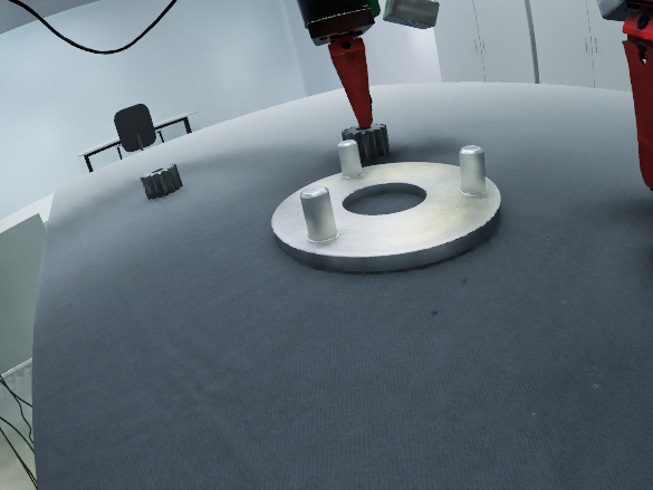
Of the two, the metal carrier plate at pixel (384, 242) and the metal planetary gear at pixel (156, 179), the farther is the metal planetary gear.
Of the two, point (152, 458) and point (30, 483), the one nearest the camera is point (152, 458).
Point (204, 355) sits 134 mm from the camera.
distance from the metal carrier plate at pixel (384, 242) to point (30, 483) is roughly 1586 mm
